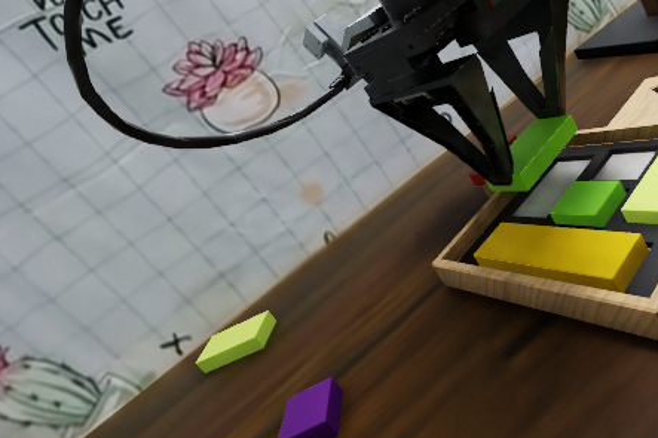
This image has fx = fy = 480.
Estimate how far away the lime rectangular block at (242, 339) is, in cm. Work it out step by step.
Physical span: about 6.1 cm
Edge pixels: (196, 361), (274, 324)
Apparent span = sqrt((274 - 196)^2 + (361 - 324)^2) = 86 px
Depth = focal length * physical span / apparent span = 480 * 6.1 / 86 = 34.0 cm
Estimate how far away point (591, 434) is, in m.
0.158
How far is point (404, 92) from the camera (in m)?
0.227
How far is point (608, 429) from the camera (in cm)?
15.7
